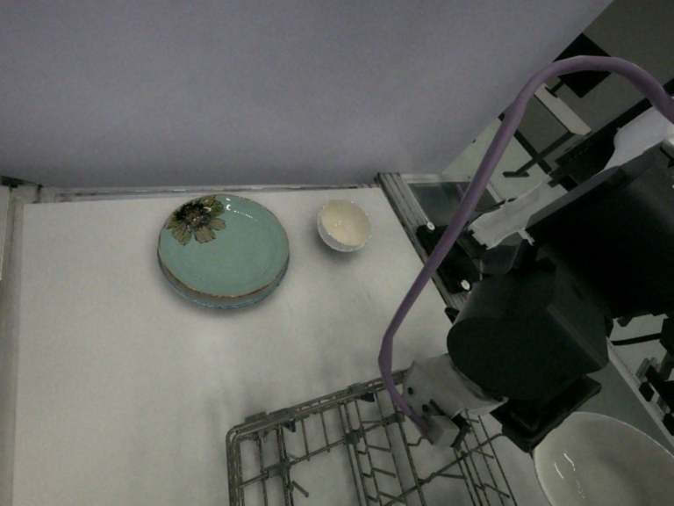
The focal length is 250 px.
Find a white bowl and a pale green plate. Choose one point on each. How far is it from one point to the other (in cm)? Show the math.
White bowl: at (334, 215), depth ≈ 57.8 cm
Pale green plate: at (194, 255), depth ≈ 41.1 cm
Gap in the image plane ≈ 24.4 cm
Depth gap = 57.8 - 41.1 = 16.7 cm
Distance = √(gap in the image plane² + depth gap²) = √(24.4² + 16.7²) = 29.6 cm
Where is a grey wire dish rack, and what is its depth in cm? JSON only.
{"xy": [263, 426], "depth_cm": 22.6}
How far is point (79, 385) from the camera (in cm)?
30.8
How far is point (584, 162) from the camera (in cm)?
31.7
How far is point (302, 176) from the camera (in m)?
0.66
